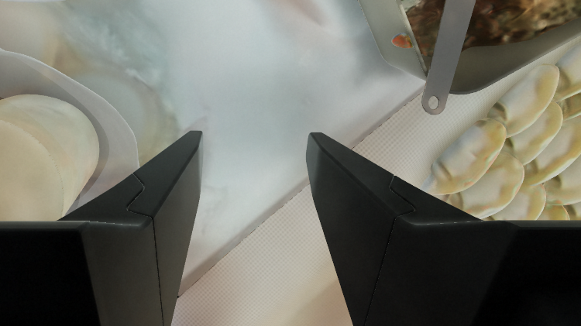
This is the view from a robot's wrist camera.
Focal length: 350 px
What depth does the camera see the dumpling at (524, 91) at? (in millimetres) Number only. 225
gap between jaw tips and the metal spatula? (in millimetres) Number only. 140
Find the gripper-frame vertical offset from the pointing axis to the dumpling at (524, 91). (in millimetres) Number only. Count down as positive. +25
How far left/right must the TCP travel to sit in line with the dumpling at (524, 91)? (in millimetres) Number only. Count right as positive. +181
